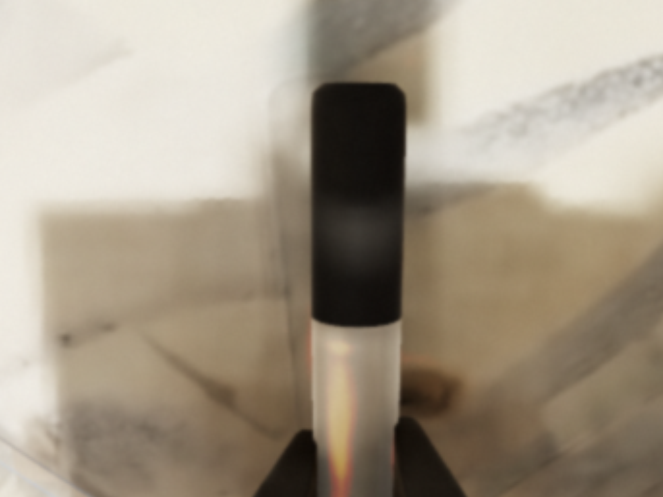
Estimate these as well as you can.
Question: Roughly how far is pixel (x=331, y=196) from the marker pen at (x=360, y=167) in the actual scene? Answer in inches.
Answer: 0.2 in

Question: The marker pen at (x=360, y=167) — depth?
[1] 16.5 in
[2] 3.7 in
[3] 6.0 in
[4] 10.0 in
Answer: 2

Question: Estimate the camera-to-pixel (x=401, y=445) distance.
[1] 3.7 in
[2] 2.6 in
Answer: 1

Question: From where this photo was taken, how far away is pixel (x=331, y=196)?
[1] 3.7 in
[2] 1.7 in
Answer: 1

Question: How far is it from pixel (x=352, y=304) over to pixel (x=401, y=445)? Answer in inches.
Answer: 0.7 in

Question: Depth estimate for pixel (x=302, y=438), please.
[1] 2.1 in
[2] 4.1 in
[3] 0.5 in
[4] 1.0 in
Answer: 2

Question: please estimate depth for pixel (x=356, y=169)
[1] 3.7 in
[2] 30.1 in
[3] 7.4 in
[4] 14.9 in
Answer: 1

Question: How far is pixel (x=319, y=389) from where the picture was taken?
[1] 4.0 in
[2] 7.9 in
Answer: 1

